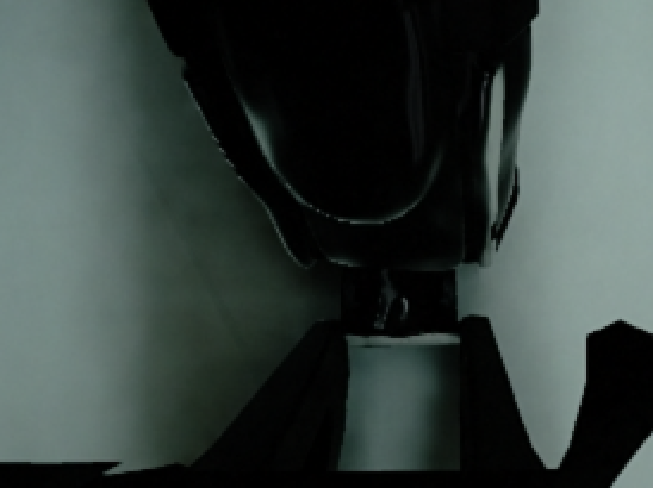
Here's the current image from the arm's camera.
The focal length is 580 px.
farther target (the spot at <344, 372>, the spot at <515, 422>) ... spot at <344, 372>
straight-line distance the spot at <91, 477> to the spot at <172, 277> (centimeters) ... 12
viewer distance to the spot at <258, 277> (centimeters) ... 13
